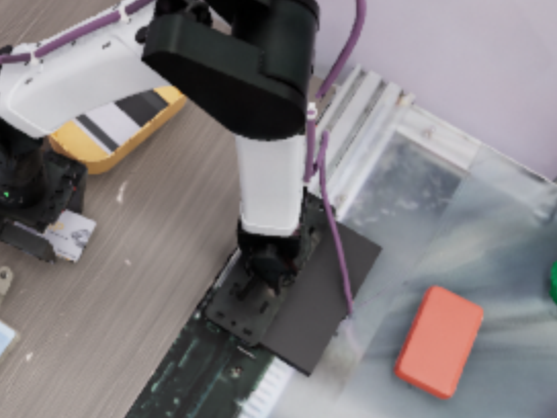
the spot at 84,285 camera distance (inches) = 34.4
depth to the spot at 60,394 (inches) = 32.2
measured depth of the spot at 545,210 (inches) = 40.5
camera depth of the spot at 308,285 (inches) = 35.7
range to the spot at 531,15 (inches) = 34.9
